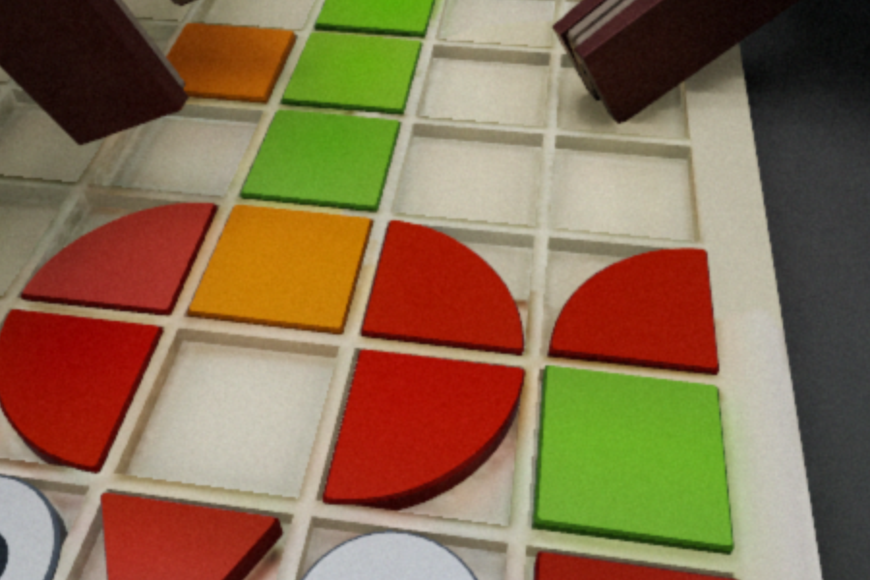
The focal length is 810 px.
From the image, the width of the red quarter tile at column 385, row 435 is estimated at 0.02 m.
In this image, the depth of the green square tile at column 644, row 463 is roughly 0.11 m.
Measured across, the green square tile at column 644, row 463 comes to 0.03 m.
Looking at the red quarter tile at column 385, row 435 and the orange square tile at column 240, row 70, the camera sits closer to the red quarter tile.
